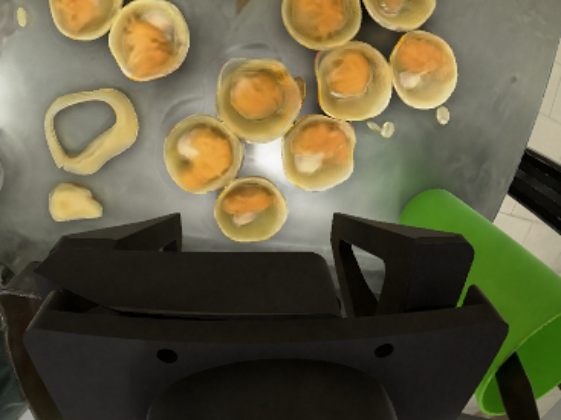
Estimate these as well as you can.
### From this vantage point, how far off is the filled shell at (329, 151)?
It's 25cm away.

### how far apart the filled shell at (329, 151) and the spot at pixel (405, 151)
Around 7cm.

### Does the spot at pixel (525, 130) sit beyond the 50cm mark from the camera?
no

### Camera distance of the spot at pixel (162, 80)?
It's roughly 23cm from the lens.

